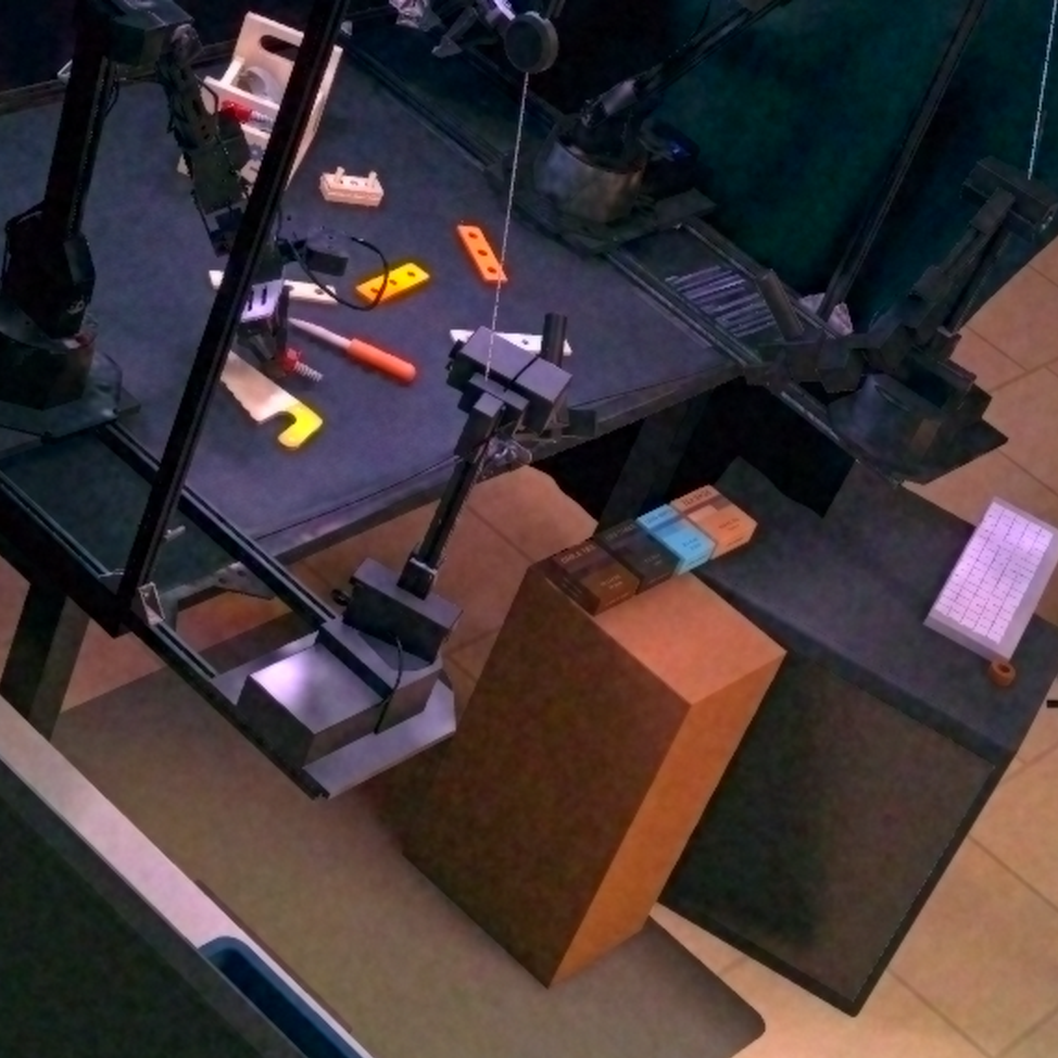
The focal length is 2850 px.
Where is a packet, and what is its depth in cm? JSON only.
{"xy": [712, 523], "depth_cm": 356.2}
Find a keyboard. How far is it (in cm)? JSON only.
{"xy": [1010, 540], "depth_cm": 377.8}
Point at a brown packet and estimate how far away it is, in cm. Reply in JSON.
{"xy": [584, 562], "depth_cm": 341.6}
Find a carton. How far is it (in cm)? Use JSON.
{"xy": [525, 775], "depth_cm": 352.6}
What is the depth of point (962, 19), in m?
3.305
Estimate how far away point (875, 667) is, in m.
3.496
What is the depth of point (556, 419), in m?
2.816
